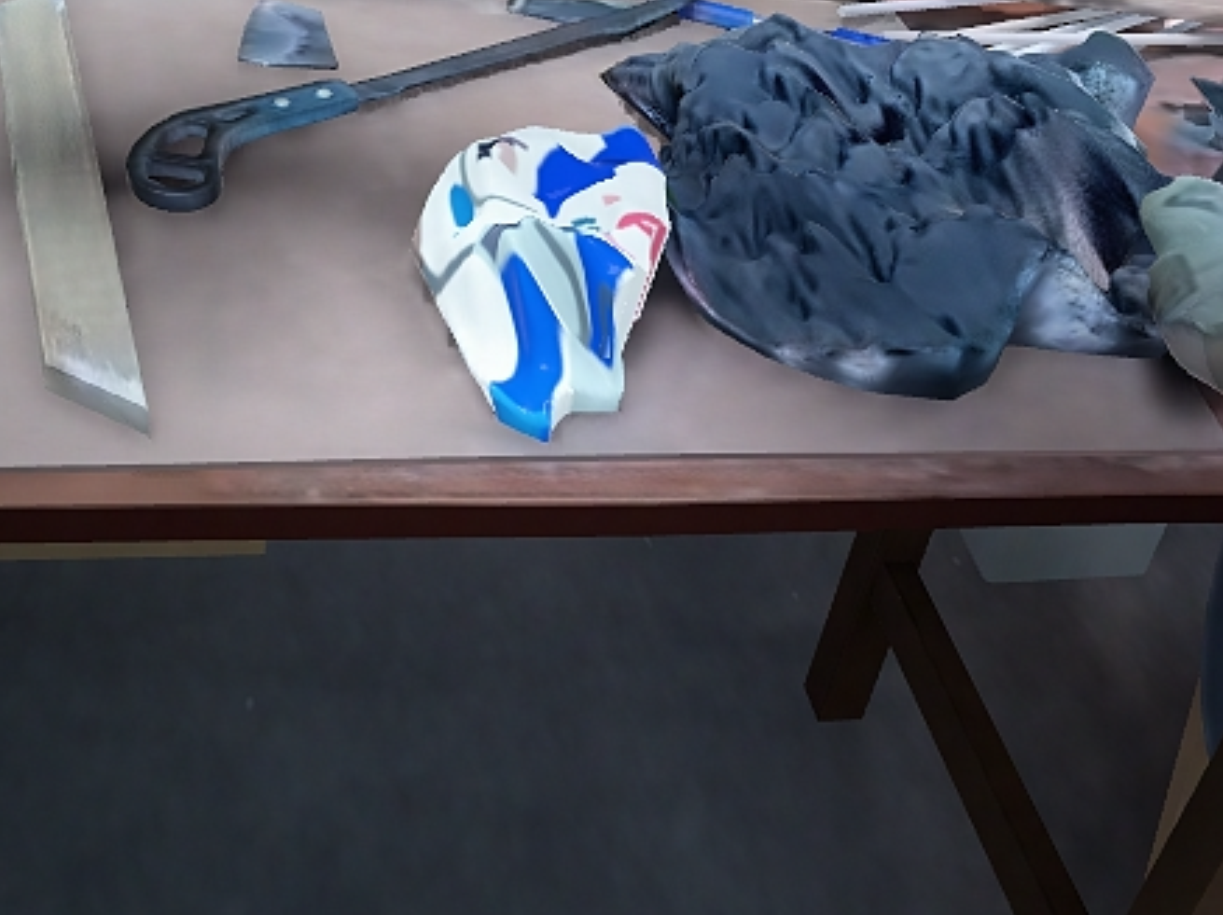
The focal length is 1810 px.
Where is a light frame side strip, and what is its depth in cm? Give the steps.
Location: (74, 197)
Endpoints: (19, 223), (106, 205)
Size in the image = sqrt((106 - 19)^2 + (223 - 205)^2) = 89 px
Actual size: about 3.1 cm
Depth = focal length * actual size / size in the image = 1810 * 3.1 / 89 = 63.0 cm
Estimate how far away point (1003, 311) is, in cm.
66.5
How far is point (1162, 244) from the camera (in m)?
0.710
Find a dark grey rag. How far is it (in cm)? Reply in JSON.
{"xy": [1028, 188], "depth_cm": 71.4}
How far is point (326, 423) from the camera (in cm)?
58.5
